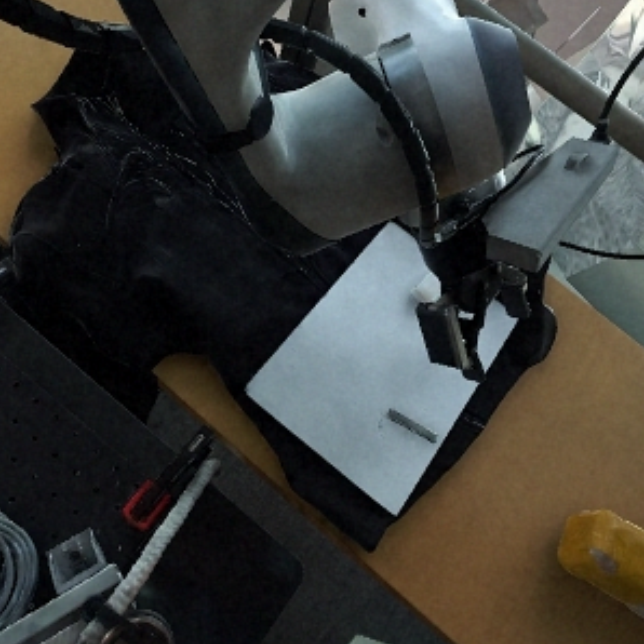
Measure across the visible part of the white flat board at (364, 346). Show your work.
Physical span ≈ 20.0 cm
Edges: (315, 305), (454, 421)
Span in the image = √((454 - 315)² + (421 - 305)²) = 181 px
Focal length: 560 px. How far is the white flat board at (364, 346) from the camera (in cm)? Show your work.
Distance = focal length × physical span / span in the image = 560 × 20.0 / 181 = 61.9 cm
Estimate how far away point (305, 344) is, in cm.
60.8
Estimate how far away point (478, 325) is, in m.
0.485
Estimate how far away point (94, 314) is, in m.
0.580
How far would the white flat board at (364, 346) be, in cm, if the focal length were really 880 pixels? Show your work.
Distance = focal length × physical span / span in the image = 880 × 20.0 / 181 = 97.2 cm
